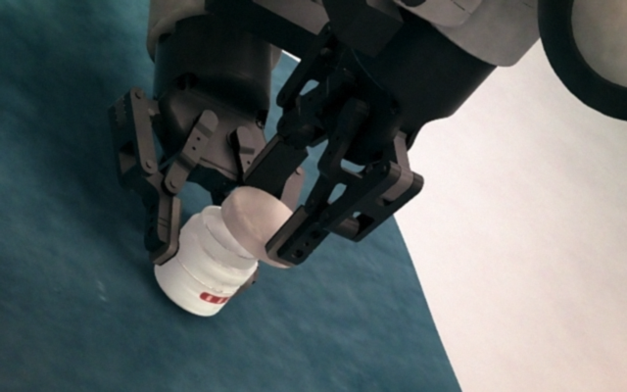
The camera sees pixel (358, 194) at a depth of 104 centimeters.
The 3D distance between pixel (451, 64) and pixel (405, 80) comes to 3 centimeters.
The camera sees pixel (318, 56) at a depth of 112 centimeters.
Of pixel (286, 10) and pixel (405, 80), the more remote from the camera is pixel (286, 10).
The z-distance from the camera to pixel (301, 13) is 120 centimeters.
